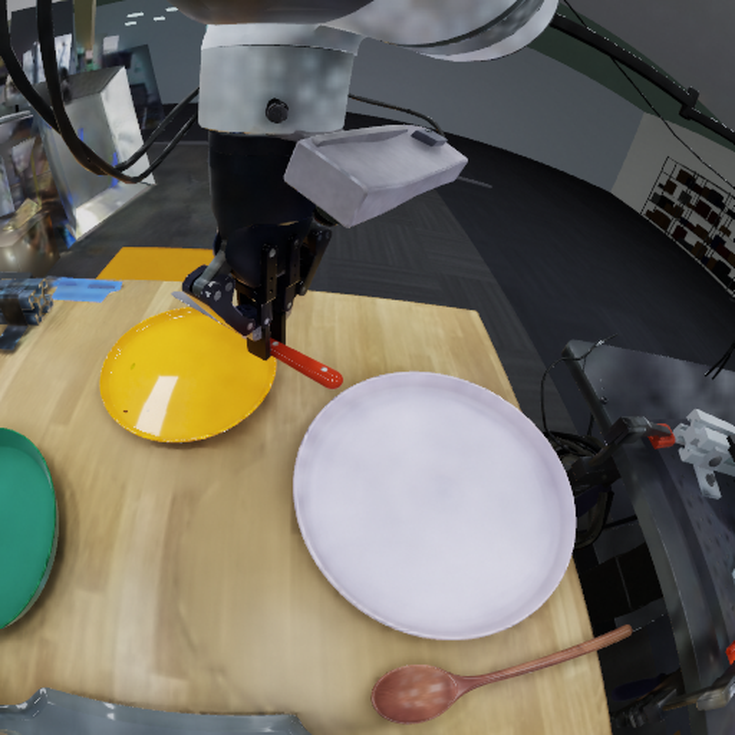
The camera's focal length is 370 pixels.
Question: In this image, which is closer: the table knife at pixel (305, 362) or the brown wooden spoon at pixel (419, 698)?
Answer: the brown wooden spoon

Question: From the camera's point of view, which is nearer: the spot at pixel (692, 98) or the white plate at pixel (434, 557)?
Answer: the white plate at pixel (434, 557)

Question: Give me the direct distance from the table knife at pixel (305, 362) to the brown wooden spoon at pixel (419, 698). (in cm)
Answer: approximately 26.2 cm

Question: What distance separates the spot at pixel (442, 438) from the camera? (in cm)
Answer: approximately 33.3 cm

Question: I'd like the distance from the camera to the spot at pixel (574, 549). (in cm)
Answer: approximately 37.6 cm

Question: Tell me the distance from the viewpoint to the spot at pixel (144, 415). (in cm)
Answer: approximately 28.3 cm

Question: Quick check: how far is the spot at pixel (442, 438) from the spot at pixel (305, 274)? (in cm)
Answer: approximately 18.8 cm

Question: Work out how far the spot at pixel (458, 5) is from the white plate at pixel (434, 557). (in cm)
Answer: approximately 31.0 cm

